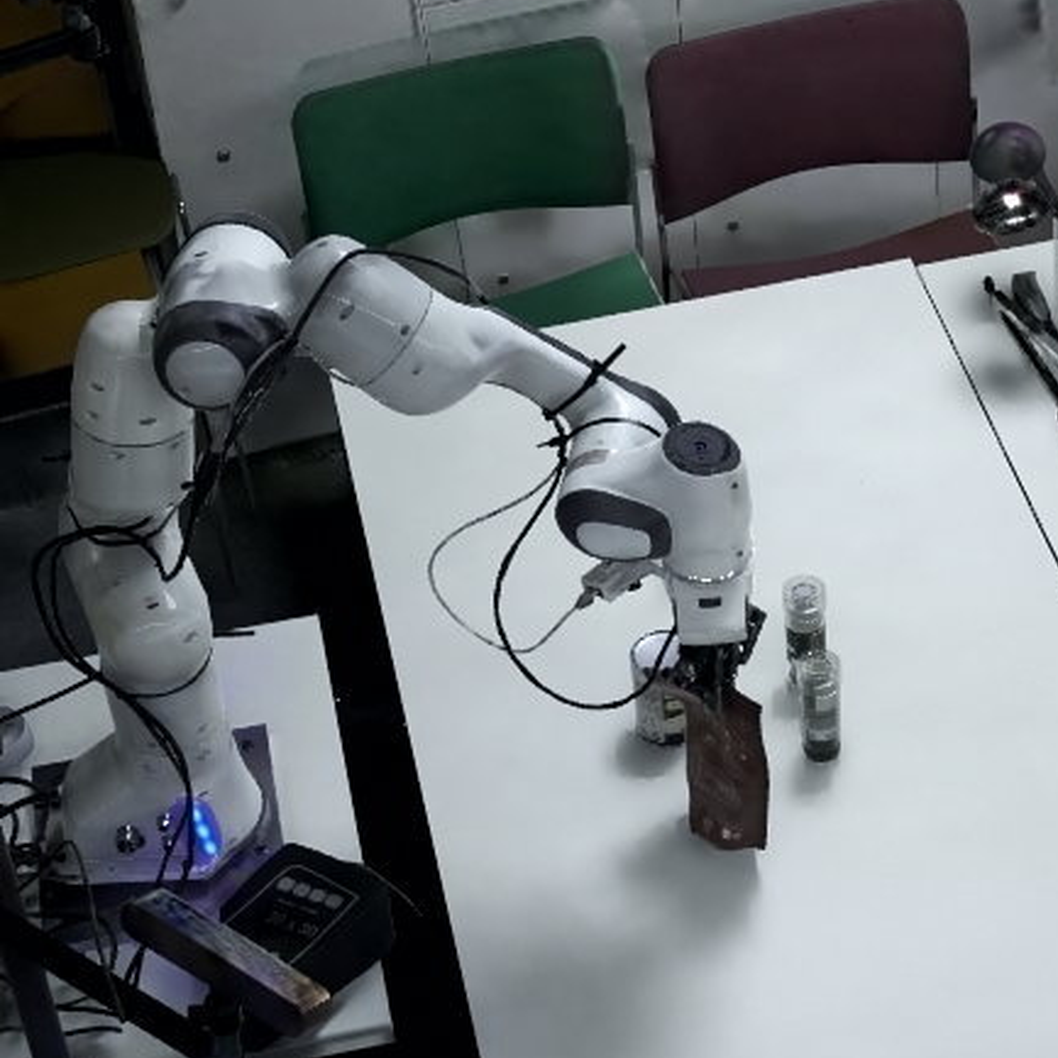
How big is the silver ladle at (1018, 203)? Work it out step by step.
Actual size ≈ 8.5 cm
Edge pixels: (973, 215), (1046, 197)
Size in pixels = √((1046 − 973)² + (215 − 197)²) = 75 px
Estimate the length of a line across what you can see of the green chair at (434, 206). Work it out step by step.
Actual size ≈ 48.3 cm
Edge pixels: (305, 232), (634, 167)
Size in pixels = √((634 − 305)² + (232 − 167)²) = 335 px
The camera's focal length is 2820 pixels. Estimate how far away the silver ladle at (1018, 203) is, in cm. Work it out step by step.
Distance = focal length × actual size ÷ size in pixels = 2820 × 8.5 ÷ 75 = 319.6 cm
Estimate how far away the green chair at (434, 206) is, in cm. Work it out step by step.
Distance = focal length × actual size ÷ size in pixels = 2820 × 48.3 ÷ 335 = 406.6 cm
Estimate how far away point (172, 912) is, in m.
2.031
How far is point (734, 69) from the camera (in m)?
3.941
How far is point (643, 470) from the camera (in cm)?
253.6
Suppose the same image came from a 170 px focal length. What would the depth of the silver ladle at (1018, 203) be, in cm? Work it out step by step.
Distance = focal length × actual size ÷ size in pixels = 170 × 8.5 ÷ 75 = 19.3 cm
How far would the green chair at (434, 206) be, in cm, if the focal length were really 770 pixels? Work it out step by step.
Distance = focal length × actual size ÷ size in pixels = 770 × 48.3 ÷ 335 = 111.0 cm
